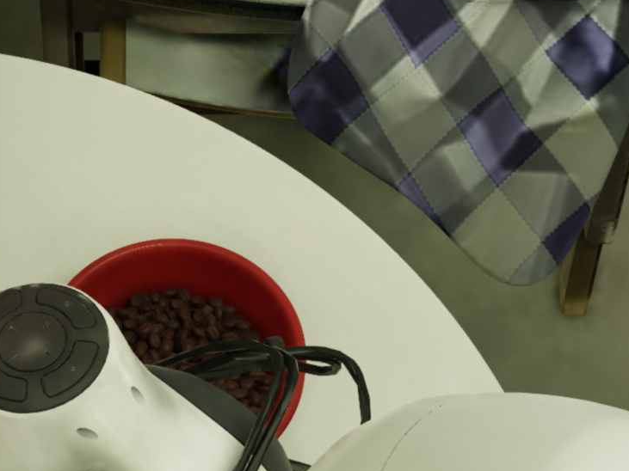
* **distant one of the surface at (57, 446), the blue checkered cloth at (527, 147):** The blue checkered cloth at (527, 147)
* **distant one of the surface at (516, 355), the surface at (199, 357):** The surface at (516, 355)
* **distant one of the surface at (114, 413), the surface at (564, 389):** The surface at (564, 389)
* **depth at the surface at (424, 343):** 1.62 meters
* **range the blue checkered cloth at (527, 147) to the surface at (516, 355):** 0.58 meters
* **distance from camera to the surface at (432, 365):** 1.61 meters
